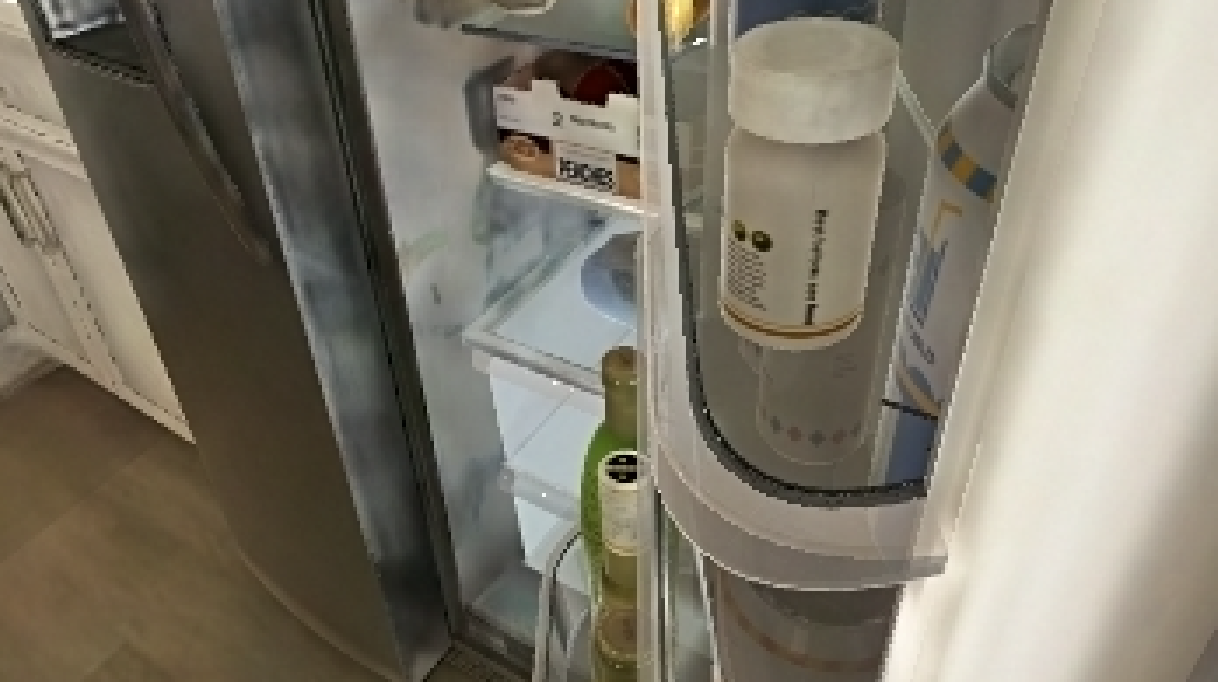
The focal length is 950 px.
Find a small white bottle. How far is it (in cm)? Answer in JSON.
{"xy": [775, 190], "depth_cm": 26.1}
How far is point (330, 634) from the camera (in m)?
1.388
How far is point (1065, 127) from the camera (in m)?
0.093
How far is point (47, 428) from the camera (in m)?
1.944
